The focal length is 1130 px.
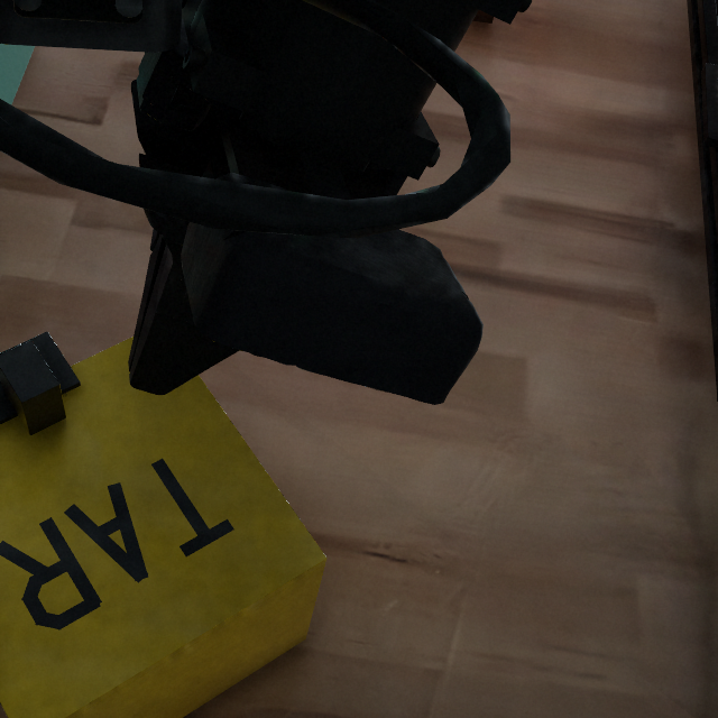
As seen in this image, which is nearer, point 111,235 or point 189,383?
point 189,383

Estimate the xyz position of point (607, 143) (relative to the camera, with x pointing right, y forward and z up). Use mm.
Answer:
(118, 537, 103)

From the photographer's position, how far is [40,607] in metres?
0.311

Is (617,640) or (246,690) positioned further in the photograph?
(617,640)

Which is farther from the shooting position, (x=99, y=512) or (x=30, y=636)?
(x=99, y=512)

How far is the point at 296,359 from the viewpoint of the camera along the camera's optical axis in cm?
20.5

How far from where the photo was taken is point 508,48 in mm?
563

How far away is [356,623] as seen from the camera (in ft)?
1.302

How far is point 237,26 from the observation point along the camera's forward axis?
24.2 centimetres

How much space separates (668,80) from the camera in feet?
1.856

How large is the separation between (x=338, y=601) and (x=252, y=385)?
9.4 cm

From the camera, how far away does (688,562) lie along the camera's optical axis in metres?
0.425

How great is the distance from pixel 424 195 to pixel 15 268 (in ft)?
1.141

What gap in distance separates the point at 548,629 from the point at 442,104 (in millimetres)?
257

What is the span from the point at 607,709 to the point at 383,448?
0.124 m

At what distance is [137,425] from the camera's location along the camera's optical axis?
0.344 meters

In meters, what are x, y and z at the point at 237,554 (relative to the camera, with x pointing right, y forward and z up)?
(-0.035, 0.326, -0.057)

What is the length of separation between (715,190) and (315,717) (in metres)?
0.293

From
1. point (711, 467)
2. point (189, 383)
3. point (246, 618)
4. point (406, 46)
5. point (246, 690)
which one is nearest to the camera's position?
point (406, 46)

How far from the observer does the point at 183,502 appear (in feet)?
1.092

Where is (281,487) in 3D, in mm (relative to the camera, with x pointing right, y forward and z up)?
(-29, 421, -48)

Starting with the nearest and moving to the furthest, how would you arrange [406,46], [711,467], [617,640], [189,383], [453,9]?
[406,46] < [453,9] < [189,383] < [617,640] < [711,467]

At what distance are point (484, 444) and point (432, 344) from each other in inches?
9.31
